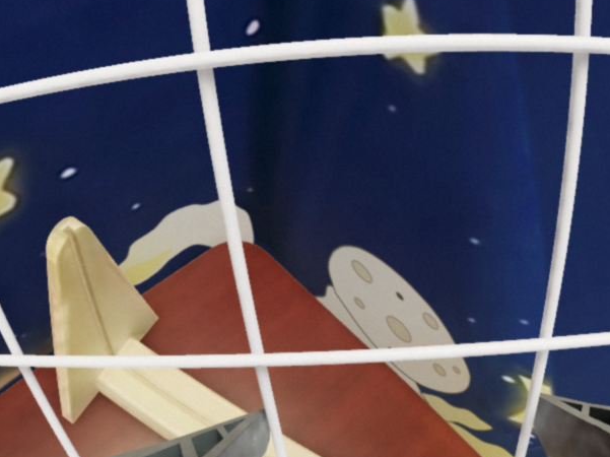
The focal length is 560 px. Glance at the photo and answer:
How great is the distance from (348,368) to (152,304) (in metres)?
0.19

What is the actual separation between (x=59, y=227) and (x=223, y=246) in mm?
257

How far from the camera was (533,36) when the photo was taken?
0.208ft

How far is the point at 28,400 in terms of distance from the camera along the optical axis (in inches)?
16.97

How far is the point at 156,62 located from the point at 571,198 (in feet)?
0.20

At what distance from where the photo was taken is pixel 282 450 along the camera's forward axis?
0.349ft

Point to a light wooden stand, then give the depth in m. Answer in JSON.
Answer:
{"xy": [82, 292], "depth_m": 0.353}

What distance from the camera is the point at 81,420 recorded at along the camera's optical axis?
0.43m

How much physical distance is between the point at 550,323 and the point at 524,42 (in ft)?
0.15

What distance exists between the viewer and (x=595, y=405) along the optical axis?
8.6 centimetres

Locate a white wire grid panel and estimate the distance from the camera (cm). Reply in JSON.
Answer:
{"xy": [583, 17], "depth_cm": 6.3}

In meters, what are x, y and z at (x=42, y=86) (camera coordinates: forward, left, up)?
(0.071, 0.036, 0.020)

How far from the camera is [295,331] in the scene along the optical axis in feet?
1.69

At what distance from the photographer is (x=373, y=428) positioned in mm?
466

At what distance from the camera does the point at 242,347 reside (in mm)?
496

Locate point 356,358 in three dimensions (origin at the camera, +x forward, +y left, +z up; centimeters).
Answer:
(9.0, -0.8, -2.1)
